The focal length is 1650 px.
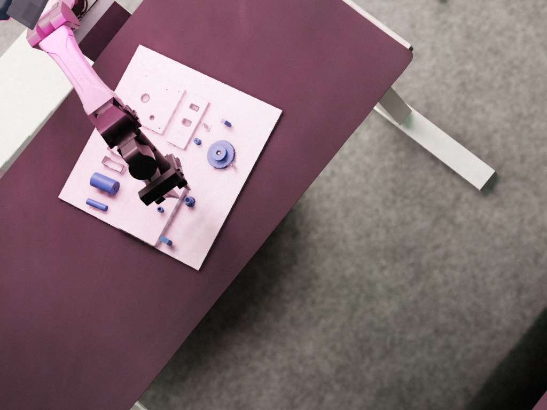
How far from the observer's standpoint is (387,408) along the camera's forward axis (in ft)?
13.674

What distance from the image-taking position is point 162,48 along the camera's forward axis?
3.640 meters

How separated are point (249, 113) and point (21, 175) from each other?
1.805 ft

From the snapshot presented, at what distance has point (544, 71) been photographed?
13.909 feet

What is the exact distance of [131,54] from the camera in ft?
12.013

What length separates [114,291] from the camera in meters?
3.539

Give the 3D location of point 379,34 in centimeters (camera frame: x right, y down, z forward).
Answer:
(22.4, -36.0, 347.6)

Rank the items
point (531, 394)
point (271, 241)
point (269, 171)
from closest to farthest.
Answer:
point (269, 171), point (531, 394), point (271, 241)

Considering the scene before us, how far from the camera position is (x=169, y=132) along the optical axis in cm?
356.9

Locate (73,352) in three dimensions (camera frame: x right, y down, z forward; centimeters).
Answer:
(-42.8, 31.6, 353.7)

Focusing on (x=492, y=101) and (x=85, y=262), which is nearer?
(x=85, y=262)

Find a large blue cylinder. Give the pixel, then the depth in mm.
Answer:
(109,187), 3558 mm

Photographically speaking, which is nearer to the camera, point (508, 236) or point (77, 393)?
point (77, 393)

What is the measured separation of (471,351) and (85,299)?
1.080 meters

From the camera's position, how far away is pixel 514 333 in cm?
410.5

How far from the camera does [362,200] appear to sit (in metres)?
4.321

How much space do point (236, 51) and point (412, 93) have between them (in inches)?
34.97

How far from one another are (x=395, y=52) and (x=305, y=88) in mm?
207

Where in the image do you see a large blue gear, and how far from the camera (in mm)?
(222, 146), 3506 mm
